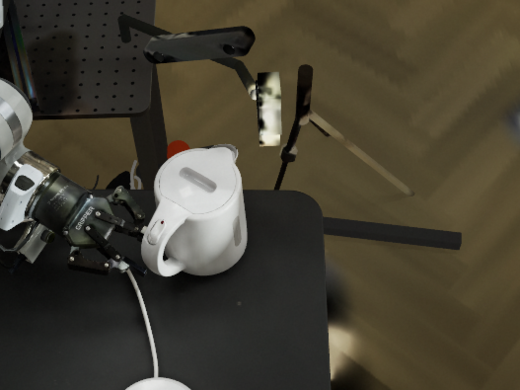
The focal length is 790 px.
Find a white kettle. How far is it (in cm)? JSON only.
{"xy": [208, 217], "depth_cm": 107.1}
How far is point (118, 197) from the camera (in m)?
1.119
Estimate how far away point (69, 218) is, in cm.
108.2
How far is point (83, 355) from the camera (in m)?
1.128
